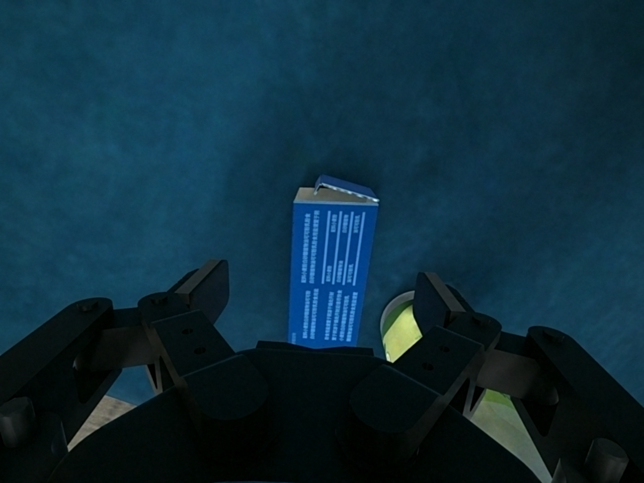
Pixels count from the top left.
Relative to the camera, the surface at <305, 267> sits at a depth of 20.7 centimeters.
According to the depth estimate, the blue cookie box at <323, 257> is 20.4 centimeters from the camera.
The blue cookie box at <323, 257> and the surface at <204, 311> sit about 9.7 centimeters from each other.
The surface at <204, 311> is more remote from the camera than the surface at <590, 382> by 4.4 centimeters.
